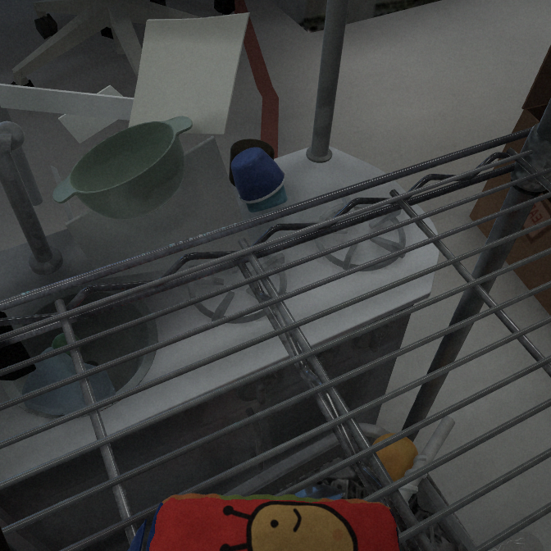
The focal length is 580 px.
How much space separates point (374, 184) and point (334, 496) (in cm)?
42.5

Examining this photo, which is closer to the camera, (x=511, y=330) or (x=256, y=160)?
(x=511, y=330)

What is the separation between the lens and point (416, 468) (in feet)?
2.240

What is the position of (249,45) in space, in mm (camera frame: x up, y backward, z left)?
(746, -1873, 84)

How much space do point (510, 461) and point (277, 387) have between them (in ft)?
1.851

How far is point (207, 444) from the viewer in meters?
0.722

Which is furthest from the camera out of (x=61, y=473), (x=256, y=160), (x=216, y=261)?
(x=256, y=160)

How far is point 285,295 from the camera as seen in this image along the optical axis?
1.111 ft

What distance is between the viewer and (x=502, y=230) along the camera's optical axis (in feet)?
1.624

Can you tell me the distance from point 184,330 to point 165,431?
0.369 feet

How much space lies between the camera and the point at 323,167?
81.3 cm

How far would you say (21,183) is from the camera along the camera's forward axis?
591 millimetres

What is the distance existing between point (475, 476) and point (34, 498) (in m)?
0.725

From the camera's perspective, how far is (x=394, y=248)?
696mm

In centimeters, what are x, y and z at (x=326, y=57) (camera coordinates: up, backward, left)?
(26.8, -70.9, -6.3)

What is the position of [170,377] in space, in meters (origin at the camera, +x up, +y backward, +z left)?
(-0.053, -0.305, 0.054)

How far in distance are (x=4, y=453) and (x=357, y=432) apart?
41.2cm

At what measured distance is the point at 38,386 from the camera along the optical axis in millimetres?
596

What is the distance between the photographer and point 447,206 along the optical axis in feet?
1.273

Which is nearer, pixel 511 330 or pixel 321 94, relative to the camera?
pixel 511 330

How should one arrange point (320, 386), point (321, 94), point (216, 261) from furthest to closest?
point (321, 94)
point (216, 261)
point (320, 386)

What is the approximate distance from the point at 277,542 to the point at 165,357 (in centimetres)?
46.3

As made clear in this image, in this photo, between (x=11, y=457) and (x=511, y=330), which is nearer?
(x=511, y=330)
